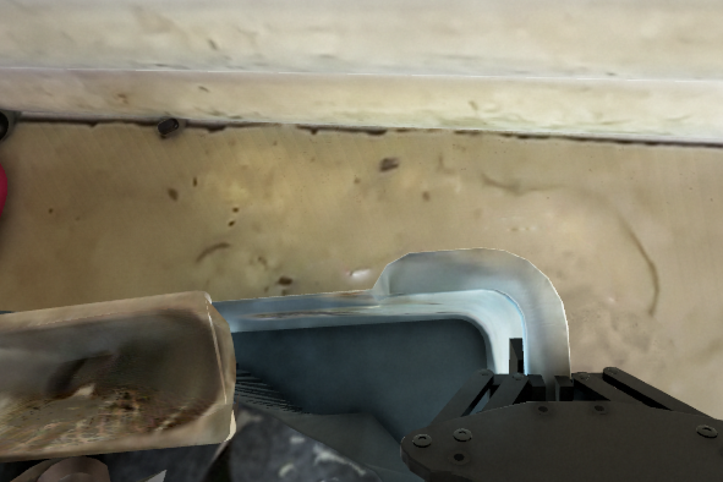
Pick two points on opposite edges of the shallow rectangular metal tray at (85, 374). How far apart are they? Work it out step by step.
Actual size ≈ 5.4 cm
Edges: (79, 304), (92, 454)
Apparent size = √((92 - 79)² + (454 - 304)²) = 151 px
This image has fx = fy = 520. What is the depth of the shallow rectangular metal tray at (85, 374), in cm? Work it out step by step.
Distance = focal length · actual size / apparent size = 520 · 5.4 / 151 = 18.6 cm
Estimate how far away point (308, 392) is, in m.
0.295
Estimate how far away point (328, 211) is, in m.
0.317
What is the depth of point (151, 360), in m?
0.199
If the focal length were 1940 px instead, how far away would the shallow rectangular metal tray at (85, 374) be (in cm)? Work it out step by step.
Distance = focal length · actual size / apparent size = 1940 · 5.4 / 151 = 69.4 cm
